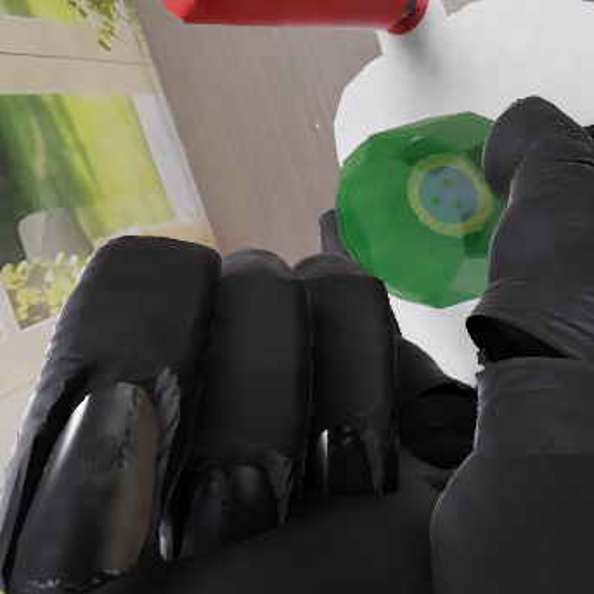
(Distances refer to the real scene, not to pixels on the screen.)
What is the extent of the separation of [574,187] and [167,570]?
73 mm

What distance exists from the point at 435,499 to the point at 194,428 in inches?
1.34

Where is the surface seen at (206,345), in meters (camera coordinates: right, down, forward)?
(-0.011, 0.004, 0.047)

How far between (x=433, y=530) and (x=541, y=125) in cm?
7.2

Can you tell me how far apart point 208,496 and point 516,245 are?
5.4cm

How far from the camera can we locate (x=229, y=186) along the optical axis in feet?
1.23

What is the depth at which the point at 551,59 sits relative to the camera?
87 mm

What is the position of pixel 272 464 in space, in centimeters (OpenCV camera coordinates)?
(-0.3, 1.7, 4.9)

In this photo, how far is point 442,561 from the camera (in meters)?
0.04

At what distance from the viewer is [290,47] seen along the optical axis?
8.77 inches

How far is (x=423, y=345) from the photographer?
186 mm

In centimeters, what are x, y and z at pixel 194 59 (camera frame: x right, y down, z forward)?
(-10.7, -25.2, 31.4)

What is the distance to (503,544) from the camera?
3.6 cm

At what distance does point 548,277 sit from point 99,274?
0.06 metres

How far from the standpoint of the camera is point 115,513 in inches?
1.53

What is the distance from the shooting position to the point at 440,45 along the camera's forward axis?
104mm

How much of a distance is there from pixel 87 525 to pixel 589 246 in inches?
2.57

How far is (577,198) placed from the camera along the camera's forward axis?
0.175ft
